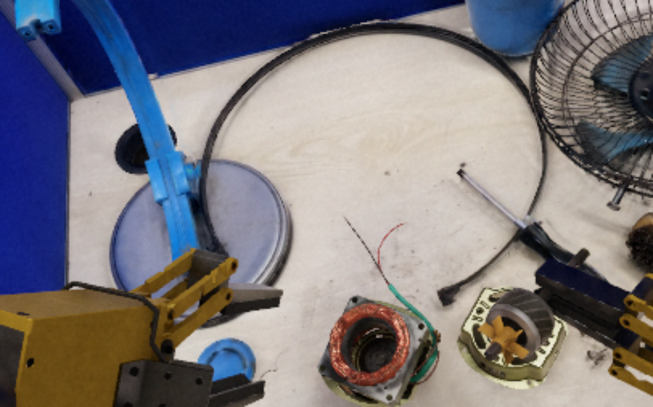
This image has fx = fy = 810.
Given the fan stand at pixel 174,206 and the orange coil stator at pixel 399,367, the farther one from the lens is the fan stand.
Checking pixel 246,308 against the black curved strip at pixel 312,42, the one with less depth is pixel 246,308.
The distance from the fan stand at pixel 174,206 to the blue cup at pixel 502,18 is 15.4 inches.
The camera is separated from pixel 401,148 by 34.7 inches.
The blue cup at pixel 502,18 sits 33.0 inches from the camera.
By my estimate, pixel 433,290 is 31.3 inches from the camera.
